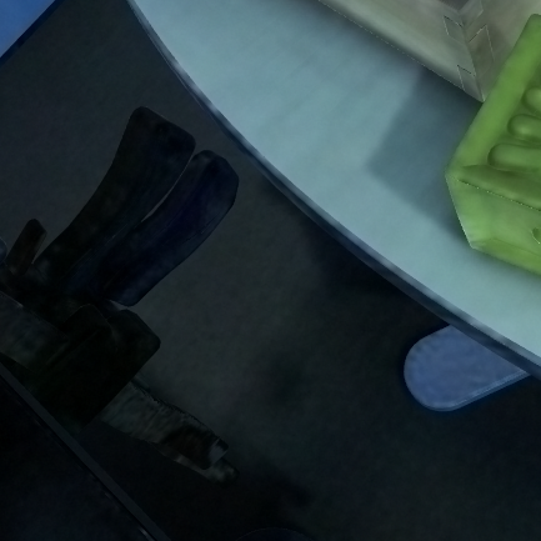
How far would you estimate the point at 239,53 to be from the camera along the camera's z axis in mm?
378

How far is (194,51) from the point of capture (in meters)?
0.384

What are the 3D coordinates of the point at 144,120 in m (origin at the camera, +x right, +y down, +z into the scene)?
(-0.045, -0.054, 0.373)

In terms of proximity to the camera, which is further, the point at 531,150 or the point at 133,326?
the point at 133,326

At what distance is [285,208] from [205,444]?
2.494 ft

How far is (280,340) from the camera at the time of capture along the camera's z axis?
1.153 meters

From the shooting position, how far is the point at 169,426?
43.5 centimetres

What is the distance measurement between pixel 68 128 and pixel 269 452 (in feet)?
1.721

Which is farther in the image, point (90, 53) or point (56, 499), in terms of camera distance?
point (90, 53)

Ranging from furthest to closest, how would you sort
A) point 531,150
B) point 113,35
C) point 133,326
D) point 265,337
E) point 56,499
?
point 113,35 → point 265,337 → point 133,326 → point 56,499 → point 531,150

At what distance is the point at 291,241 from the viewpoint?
1195 mm

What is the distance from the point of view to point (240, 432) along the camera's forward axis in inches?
44.35

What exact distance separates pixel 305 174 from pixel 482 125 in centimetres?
8.6

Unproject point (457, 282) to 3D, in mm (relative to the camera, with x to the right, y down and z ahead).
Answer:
(57, 4, 318)

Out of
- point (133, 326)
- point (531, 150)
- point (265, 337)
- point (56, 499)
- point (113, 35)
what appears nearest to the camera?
point (531, 150)

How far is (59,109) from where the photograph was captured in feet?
4.524

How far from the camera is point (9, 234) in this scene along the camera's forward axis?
1324mm

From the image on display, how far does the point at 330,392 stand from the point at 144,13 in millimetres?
756

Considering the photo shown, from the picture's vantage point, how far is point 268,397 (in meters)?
1.132

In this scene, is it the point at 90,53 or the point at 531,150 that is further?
the point at 90,53

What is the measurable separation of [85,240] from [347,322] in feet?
2.525

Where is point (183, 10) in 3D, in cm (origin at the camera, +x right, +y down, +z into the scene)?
(-3.3, -9.9, 39.4)
